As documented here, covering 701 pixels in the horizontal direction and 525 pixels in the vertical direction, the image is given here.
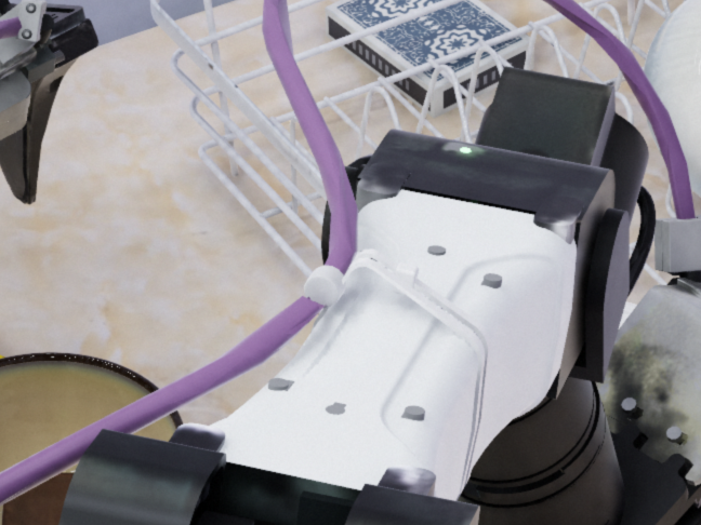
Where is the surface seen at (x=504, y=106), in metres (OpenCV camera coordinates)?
(0.049, -0.050, 0.961)

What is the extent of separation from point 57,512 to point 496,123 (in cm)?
38.1

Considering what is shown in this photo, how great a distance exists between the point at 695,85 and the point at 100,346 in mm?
297

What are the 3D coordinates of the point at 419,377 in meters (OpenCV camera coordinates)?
(0.017, 0.029, 0.747)

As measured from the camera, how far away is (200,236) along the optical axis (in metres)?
1.44

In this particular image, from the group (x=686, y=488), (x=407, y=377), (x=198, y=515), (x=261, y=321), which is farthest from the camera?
(x=261, y=321)

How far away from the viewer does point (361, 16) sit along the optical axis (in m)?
1.54

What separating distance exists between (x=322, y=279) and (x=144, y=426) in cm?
7.1

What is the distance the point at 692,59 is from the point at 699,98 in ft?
0.06

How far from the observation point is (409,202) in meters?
0.85

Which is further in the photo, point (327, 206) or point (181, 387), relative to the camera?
point (327, 206)

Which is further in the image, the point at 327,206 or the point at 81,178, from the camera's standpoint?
the point at 81,178

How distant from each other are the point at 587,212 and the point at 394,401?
14.0 centimetres

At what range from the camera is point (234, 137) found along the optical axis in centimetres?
146.0

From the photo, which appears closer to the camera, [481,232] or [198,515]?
[198,515]

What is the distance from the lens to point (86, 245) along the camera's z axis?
4.727ft

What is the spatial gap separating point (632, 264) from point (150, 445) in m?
0.33

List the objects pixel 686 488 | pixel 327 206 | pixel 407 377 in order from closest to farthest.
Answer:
pixel 407 377, pixel 327 206, pixel 686 488

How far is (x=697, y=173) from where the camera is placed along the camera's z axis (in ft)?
4.51

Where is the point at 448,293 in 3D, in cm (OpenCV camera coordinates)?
(2.6, 0.8, 79.2)

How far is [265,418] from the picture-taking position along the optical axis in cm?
71.6

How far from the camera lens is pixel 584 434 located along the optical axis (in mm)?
958

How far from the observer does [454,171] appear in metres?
0.87
